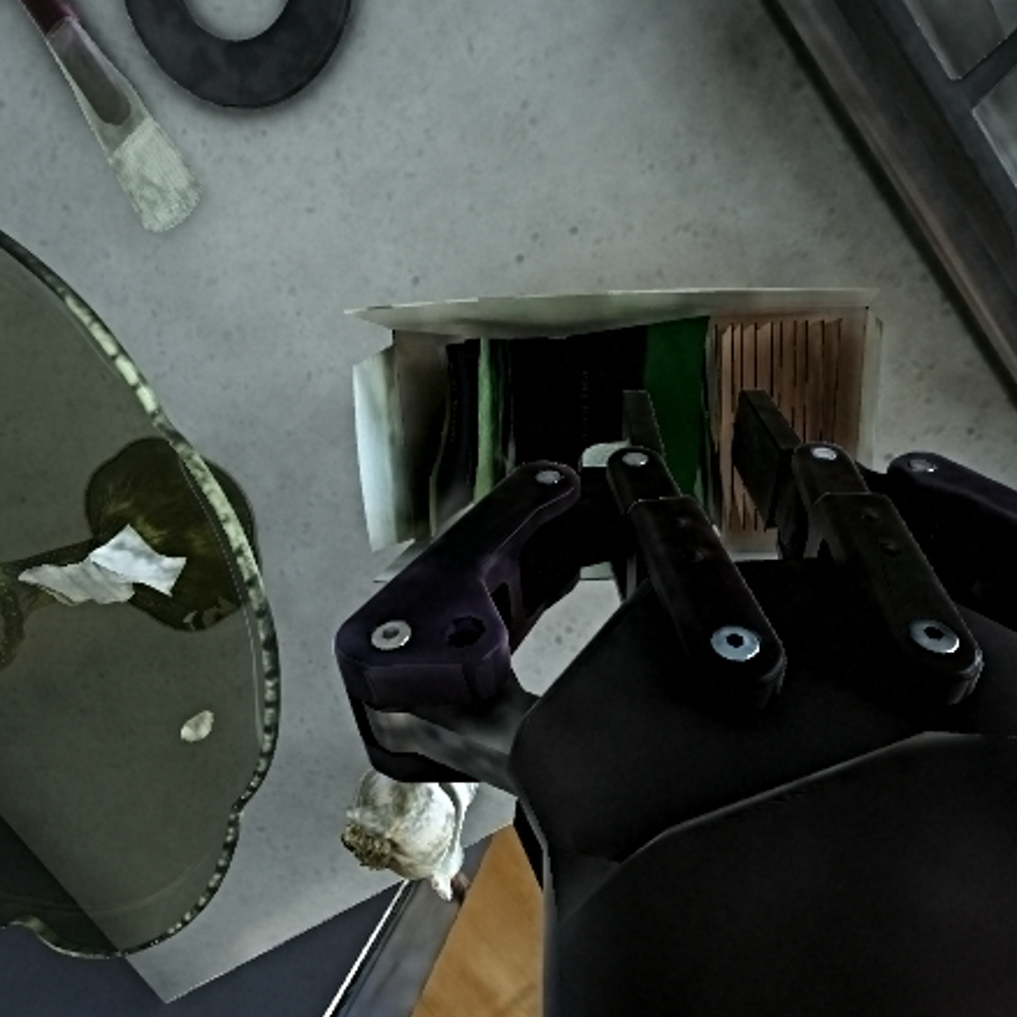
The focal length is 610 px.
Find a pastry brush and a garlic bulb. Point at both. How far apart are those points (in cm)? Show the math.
Pastry brush: at (131, 149), depth ≈ 28.7 cm
Garlic bulb: at (421, 830), depth ≈ 27.9 cm
Gap across the image ≈ 34.8 cm
Depth gap = 28.7 − 27.9 = 0.8 cm
Distance = √(gap across the image² + depth gap²) = √(34.8² + 0.8²) = 34.8 cm
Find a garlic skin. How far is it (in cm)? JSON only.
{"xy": [89, 579], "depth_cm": 21.4}
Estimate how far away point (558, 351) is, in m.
0.220
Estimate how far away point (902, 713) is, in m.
0.075
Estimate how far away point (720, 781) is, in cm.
6.8
